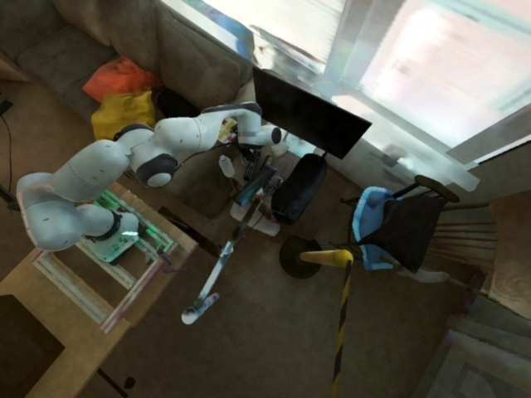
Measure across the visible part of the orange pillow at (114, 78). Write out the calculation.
True span ~ 48.7 cm
Edge pixels: (82, 88), (144, 70)
Span in pixels = sqrt((144 - 82)**2 + (88 - 70)**2) = 65 px
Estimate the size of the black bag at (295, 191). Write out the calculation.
True span ~ 41.1 cm
Edge pixels: (277, 219), (319, 155)
Span in pixels = sqrt((319 - 277)**2 + (219 - 155)**2) = 77 px
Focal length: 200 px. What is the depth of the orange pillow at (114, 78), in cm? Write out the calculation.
Depth = focal length * true span / span in pixels = 200 * 48.7 / 65 = 149.8 cm
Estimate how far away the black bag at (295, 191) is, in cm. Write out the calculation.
Depth = focal length * true span / span in pixels = 200 * 41.1 / 77 = 106.8 cm
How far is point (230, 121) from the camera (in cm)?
115.5
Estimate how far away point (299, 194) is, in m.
1.016
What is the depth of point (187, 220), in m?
1.805
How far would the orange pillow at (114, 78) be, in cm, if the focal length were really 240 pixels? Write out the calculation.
Depth = focal length * true span / span in pixels = 240 * 48.7 / 65 = 179.8 cm
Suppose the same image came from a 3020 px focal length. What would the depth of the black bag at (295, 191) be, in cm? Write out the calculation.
Depth = focal length * true span / span in pixels = 3020 * 41.1 / 77 = 1612.0 cm
